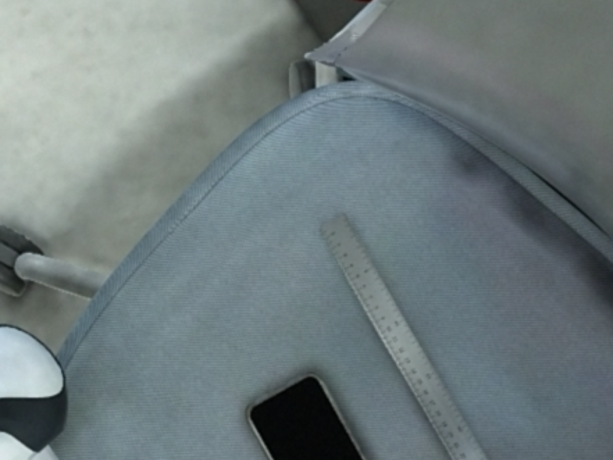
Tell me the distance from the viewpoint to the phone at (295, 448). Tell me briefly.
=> 1.86 m or so.
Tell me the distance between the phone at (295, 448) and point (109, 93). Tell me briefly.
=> About 0.60 m.
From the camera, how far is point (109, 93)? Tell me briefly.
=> Looks like 2.33 m.
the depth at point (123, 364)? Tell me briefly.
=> Roughly 1.85 m from the viewpoint.
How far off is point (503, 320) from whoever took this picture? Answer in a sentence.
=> The depth is 1.91 m.
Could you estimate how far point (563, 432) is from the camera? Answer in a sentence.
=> It's about 1.91 m away.
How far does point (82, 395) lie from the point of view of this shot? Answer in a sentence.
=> It's about 1.84 m away.
